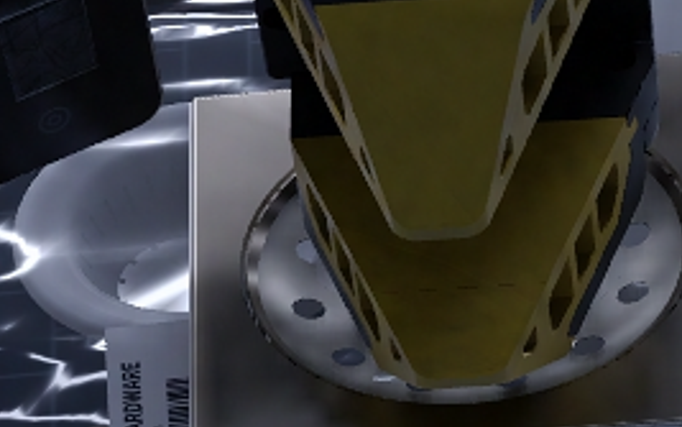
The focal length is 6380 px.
estimated depth of pixel (430,182) ... 102.9 cm.
distance camera to pixel (312,287) ... 112.3 cm.
camera-to-pixel (504,267) distance ... 107.6 cm.
pixel (504,131) distance to camera ... 102.9 cm.
pixel (504,131) ↔ pixel (504,267) distance ... 5.1 cm.
range to pixel (134,326) ... 111.8 cm.
Euclidean distance pixel (187,320) to pixel (430,182) ... 10.1 cm.
depth of pixel (187,320) ... 111.8 cm.
